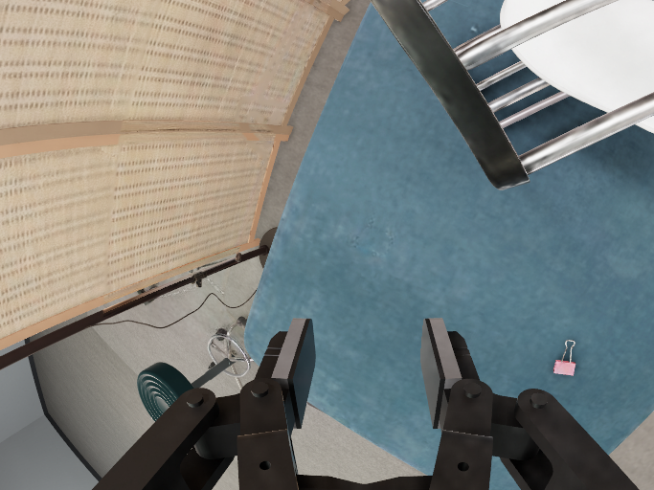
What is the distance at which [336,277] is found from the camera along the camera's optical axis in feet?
2.018

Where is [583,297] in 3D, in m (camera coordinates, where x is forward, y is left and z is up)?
(0.438, -0.353, -0.066)

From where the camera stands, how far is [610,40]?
0.625 feet

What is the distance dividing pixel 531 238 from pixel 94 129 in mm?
877

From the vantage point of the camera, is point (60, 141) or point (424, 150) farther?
point (60, 141)

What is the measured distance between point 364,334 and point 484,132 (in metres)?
0.523

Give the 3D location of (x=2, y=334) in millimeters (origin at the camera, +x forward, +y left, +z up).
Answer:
(666, 787, -183)

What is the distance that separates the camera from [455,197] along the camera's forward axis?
1.638 feet

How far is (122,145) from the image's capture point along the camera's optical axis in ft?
2.700

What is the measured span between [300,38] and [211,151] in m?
0.473

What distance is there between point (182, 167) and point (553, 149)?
105.7cm

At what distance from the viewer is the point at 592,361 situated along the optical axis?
444mm

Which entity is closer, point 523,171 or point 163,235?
point 523,171

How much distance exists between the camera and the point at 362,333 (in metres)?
0.617

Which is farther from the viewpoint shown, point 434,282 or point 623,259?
point 434,282

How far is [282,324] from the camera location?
0.693m

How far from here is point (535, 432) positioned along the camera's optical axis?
3.04 inches
